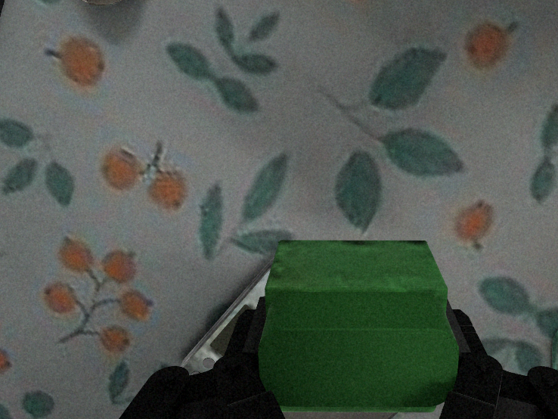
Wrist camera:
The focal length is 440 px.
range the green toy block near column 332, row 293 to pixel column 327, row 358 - 2 cm
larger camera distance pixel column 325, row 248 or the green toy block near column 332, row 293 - pixel column 325, row 248
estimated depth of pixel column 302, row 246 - 18 cm
